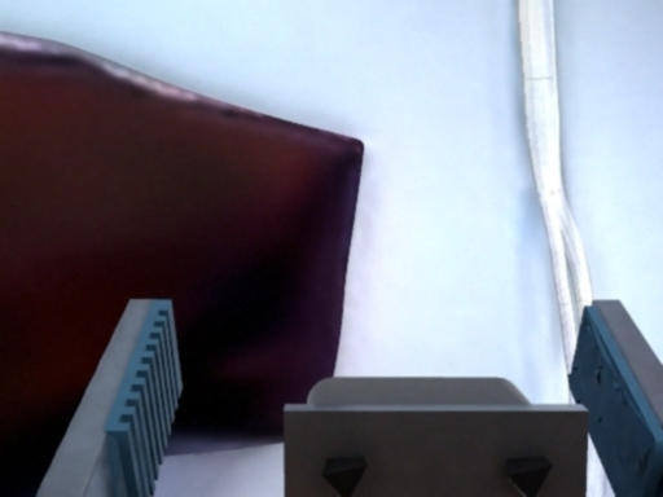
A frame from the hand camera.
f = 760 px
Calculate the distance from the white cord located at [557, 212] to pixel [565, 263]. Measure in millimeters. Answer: 17
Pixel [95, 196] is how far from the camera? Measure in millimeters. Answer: 232
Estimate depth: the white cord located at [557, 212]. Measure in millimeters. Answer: 241
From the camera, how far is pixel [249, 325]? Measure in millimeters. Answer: 242
